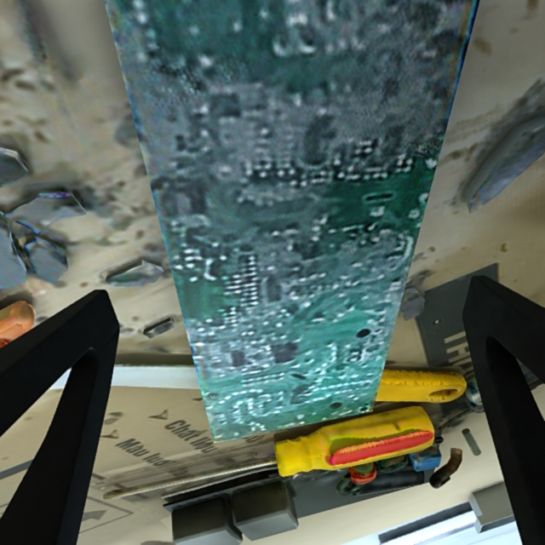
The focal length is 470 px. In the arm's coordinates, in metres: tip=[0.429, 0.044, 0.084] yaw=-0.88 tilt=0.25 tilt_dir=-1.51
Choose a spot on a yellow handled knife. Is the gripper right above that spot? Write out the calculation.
Yellow handled knife: at (439, 385)
Going straight down, the gripper lands at: (274, 256)
Error right in the picture ≈ 0.087 m
Error up in the picture ≈ -0.143 m
Picture right, in the arm's axes = (cos(yaw), sin(yaw)) = (cos(-0.88), sin(-0.88)) = (0.637, -0.771)
Picture up, in the arm's axes = (-sin(yaw), cos(yaw)) = (0.771, 0.637)
Move = error right × picture right + error up × picture up = 0.087 × (0.637, -0.771) + (-0.143) × (0.771, 0.637) = (-0.055, -0.158) m
Goal = tip + move = (0.429, 0.044) + (-0.055, -0.158) = (0.374, -0.114) m
Length of the move = √((-0.055)² + (-0.158)²) = 0.167 m
Lined up (within 0.02 m)? 0.167 ≥ 0.02, so no
